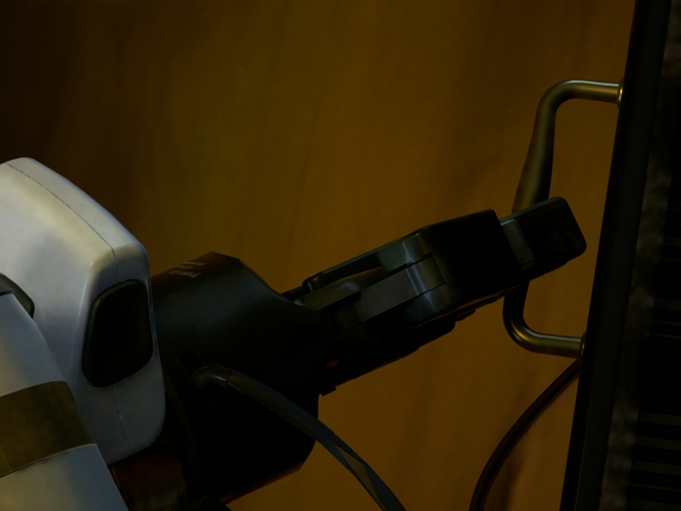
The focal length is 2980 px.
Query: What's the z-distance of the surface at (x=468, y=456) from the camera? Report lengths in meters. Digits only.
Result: 1.65
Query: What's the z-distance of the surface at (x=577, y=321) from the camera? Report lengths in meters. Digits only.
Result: 1.68
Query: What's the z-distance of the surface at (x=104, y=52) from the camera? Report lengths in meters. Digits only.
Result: 1.77
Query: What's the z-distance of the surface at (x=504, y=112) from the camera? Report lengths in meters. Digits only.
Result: 1.73
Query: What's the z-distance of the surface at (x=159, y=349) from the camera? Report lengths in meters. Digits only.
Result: 0.90
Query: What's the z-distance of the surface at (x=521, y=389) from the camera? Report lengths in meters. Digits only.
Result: 1.66
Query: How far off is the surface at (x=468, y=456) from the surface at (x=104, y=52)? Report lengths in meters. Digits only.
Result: 0.34
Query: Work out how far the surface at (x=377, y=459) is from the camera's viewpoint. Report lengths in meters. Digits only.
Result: 1.66
